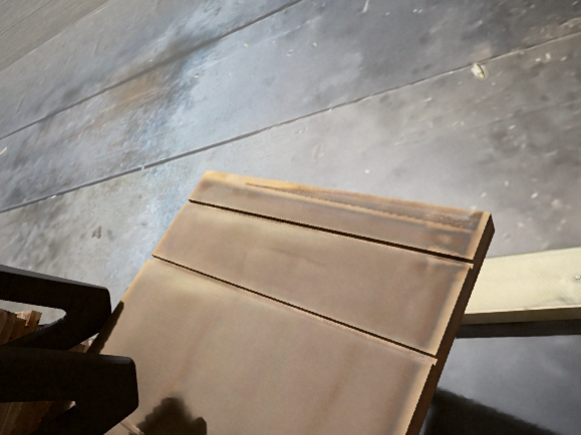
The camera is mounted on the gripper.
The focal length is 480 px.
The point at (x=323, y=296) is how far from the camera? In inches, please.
5.4 inches
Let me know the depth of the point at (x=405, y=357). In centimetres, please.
11.7 centimetres
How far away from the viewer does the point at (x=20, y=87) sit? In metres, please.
0.861 metres
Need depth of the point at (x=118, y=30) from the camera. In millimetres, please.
728 millimetres
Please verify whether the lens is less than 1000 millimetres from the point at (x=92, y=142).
yes
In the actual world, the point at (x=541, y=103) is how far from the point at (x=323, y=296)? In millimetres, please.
223 millimetres
